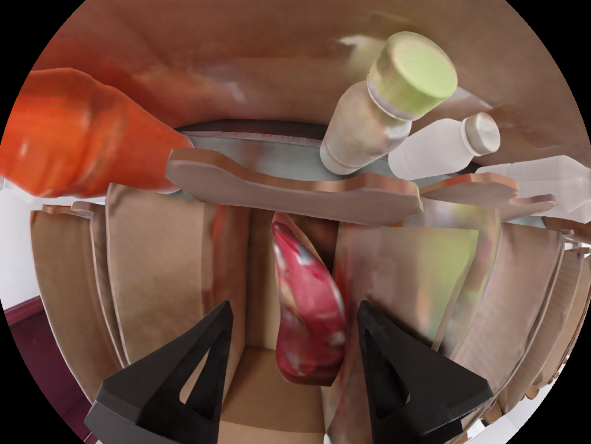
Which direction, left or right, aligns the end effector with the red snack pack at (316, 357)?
right

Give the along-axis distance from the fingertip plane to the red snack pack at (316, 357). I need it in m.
0.011 metres

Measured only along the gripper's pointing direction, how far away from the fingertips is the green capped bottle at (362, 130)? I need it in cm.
5.0 centimetres

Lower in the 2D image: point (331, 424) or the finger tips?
point (331, 424)

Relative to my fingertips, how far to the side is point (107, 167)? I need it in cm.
left 13.0 centimetres

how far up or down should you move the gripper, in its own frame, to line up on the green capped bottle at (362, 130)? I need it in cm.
up 8.7 centimetres

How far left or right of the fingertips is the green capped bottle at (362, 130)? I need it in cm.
right 3.9 centimetres

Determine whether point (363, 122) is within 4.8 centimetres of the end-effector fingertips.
no

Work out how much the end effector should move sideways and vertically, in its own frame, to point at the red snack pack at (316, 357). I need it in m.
right 0.017 metres, down 0.077 metres

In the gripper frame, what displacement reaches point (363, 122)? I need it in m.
right 0.039 metres, up 0.091 metres, forward 0.047 metres

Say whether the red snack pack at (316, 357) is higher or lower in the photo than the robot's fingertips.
lower

